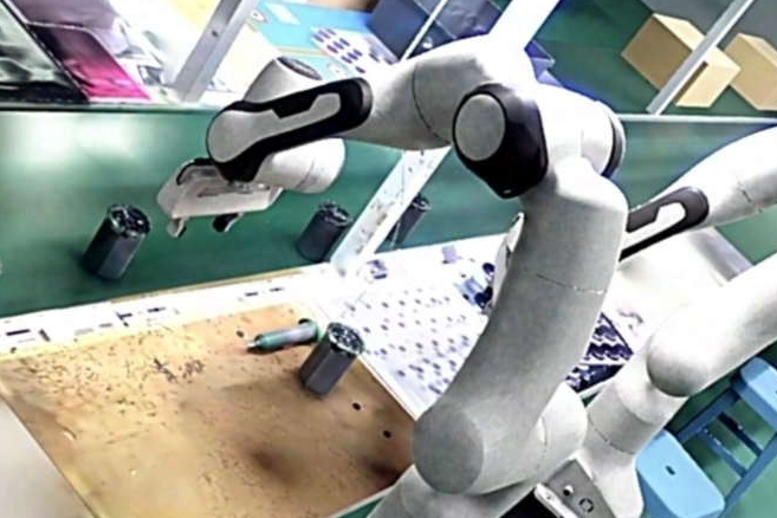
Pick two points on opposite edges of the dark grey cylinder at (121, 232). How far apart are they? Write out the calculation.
Real span ≈ 11.3 cm
Edges: (98, 277), (135, 208)
Span in the image = √((135 - 98)² + (277 - 208)²) = 78 px
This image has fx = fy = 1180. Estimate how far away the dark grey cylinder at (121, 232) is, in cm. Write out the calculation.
Depth = focal length × real span / span in the image = 1180 × 11.3 / 78 = 170.9 cm
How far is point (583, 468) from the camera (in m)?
1.863
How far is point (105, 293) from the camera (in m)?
1.677
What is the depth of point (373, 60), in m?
2.953
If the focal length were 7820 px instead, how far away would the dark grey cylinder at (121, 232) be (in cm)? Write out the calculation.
Depth = focal length × real span / span in the image = 7820 × 11.3 / 78 = 1132.9 cm
